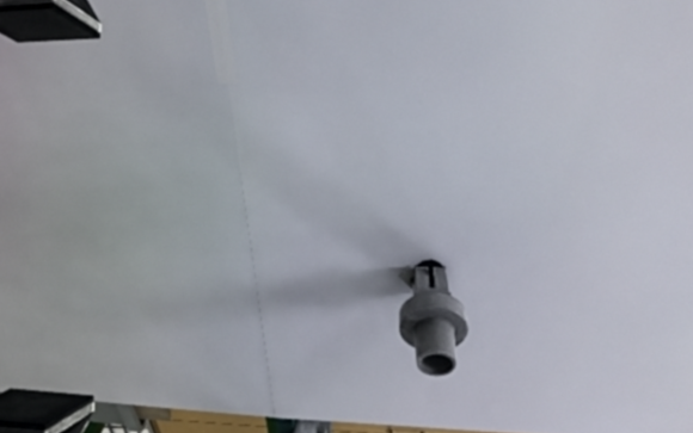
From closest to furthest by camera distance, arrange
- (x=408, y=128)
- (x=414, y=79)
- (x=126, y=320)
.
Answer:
(x=414, y=79)
(x=408, y=128)
(x=126, y=320)

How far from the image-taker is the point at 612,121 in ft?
1.416

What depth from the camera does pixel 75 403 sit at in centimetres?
13.3

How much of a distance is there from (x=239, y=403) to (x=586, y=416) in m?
0.491

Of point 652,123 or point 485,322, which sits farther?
point 485,322

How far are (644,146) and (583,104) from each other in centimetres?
7.4

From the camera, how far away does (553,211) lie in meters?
0.490

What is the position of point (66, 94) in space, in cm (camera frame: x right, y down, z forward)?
(-27.1, -11.8, 45.1)

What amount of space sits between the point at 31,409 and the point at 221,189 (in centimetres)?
38.2

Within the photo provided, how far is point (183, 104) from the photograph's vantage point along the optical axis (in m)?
0.446

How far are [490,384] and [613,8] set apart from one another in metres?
0.475

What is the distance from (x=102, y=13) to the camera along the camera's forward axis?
40.3 centimetres

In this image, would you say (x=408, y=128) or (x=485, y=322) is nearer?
(x=408, y=128)

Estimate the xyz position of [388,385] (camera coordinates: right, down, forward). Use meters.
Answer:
(0.057, 0.233, 0.669)

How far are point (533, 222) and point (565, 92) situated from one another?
0.139 m

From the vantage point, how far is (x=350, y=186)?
0.487 metres

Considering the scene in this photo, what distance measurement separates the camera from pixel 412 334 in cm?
49.3

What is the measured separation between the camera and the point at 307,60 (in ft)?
1.361

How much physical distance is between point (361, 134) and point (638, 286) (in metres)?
0.353

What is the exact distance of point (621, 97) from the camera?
1.374ft

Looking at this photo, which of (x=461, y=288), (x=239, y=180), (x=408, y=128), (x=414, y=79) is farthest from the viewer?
(x=461, y=288)

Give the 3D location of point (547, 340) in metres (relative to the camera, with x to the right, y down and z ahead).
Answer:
(0.244, 0.151, 0.598)

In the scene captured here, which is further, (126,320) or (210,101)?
(126,320)
